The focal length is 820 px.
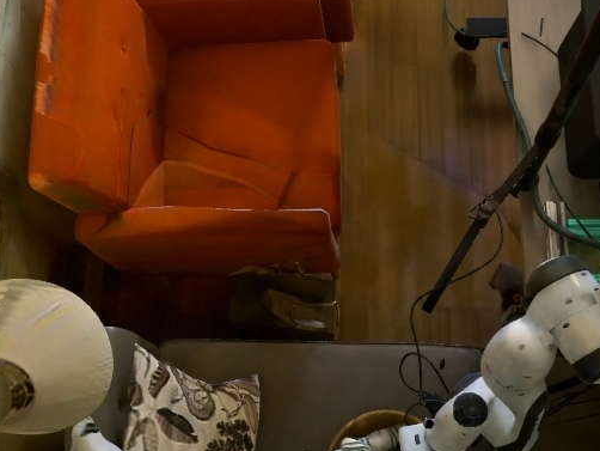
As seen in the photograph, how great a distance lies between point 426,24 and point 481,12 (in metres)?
0.196

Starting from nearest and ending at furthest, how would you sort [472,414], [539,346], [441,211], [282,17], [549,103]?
[539,346]
[472,414]
[549,103]
[282,17]
[441,211]

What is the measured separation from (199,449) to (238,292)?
0.544 m

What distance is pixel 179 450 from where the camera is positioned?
1762 mm

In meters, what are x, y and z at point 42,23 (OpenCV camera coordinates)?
(-0.579, -0.454, 1.846)

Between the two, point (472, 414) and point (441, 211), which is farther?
point (441, 211)

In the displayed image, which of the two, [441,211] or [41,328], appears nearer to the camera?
[41,328]

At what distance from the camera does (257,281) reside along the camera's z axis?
2244 millimetres

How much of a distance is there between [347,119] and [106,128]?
3.532ft

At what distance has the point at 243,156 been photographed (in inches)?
85.61

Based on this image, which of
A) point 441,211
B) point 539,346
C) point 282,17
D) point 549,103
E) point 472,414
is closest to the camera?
point 539,346

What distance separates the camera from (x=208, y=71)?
225.3 cm

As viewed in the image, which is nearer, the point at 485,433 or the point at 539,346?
the point at 539,346

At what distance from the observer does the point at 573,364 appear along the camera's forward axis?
131.4 centimetres

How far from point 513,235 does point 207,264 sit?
102.1 cm

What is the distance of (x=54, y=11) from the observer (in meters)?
1.849

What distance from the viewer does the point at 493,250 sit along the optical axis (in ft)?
8.407

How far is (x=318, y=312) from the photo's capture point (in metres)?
2.212

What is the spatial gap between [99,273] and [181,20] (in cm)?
84.8

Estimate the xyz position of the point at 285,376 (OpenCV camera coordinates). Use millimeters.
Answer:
(-37, 369, 2016)

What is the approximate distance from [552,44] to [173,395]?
117.7cm

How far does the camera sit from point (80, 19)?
183.7 cm

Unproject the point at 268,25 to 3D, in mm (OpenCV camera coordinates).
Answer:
(-86, -544, 2240)
